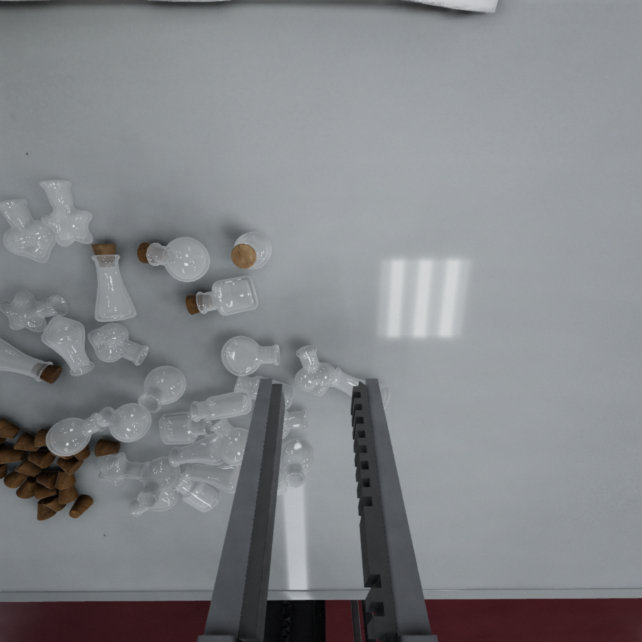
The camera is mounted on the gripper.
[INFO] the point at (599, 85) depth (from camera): 12.8 cm
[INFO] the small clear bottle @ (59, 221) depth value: 13.3 cm
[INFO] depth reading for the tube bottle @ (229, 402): 16.1 cm
